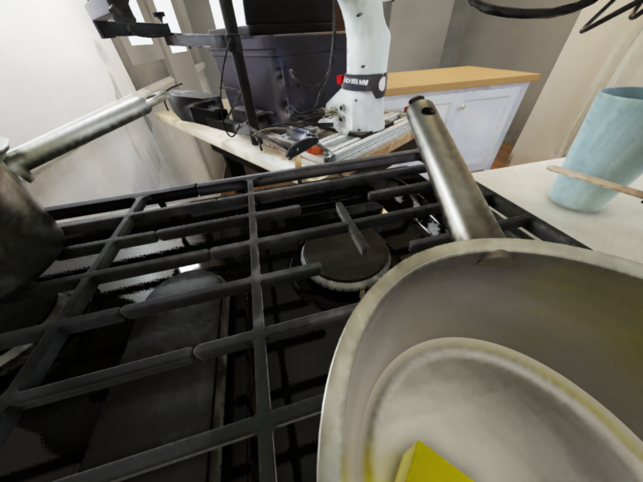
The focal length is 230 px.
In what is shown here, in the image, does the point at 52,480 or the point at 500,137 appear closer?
the point at 52,480

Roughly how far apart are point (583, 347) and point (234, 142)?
89.5 cm

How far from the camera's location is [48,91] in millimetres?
646

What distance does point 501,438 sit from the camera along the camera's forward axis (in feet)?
0.366

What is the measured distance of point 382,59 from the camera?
58.9 centimetres

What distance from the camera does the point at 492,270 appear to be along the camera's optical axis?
4.28 inches

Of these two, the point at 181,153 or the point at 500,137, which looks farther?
the point at 181,153

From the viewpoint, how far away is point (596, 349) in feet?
0.351

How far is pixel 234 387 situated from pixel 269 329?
0.245 feet

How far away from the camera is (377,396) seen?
125 mm

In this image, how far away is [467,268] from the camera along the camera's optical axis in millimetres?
108

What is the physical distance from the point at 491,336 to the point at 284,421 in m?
0.126

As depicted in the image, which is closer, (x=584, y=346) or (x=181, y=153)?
(x=584, y=346)

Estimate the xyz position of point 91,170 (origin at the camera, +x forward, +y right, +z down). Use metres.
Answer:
(0.735, -0.735, -0.224)

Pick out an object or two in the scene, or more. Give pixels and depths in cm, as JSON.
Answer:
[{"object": "stove grate", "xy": [31, 375], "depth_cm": 14.9}]

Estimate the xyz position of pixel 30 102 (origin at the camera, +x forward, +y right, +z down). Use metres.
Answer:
(0.589, -0.744, -0.355)

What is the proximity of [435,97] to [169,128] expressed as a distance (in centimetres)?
151.3

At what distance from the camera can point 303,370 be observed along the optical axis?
0.202m
